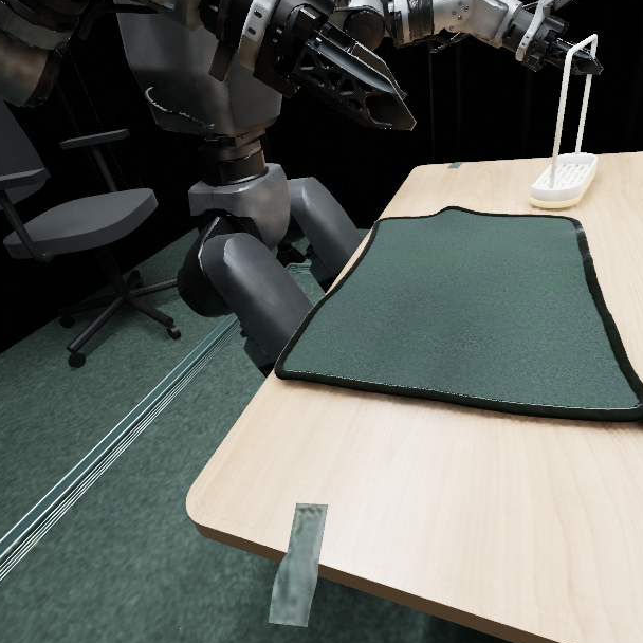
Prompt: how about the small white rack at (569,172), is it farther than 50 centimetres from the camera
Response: yes

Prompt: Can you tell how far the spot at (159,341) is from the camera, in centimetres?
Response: Estimated at 169.2 centimetres.

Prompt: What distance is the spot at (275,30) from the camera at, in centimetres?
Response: Approximately 25.2 centimetres.

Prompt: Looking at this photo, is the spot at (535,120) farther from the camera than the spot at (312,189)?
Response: yes

